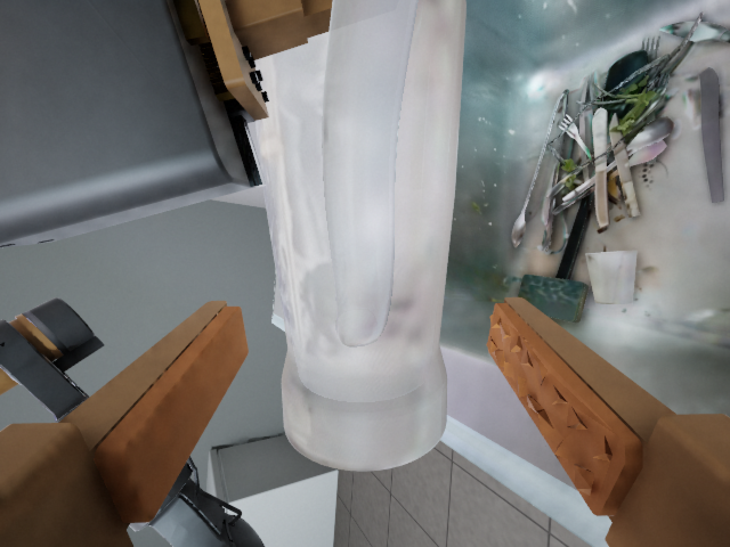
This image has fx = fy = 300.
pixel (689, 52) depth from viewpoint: 0.41 metres
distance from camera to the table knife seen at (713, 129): 0.39 metres
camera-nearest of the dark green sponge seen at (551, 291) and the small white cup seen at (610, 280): the small white cup
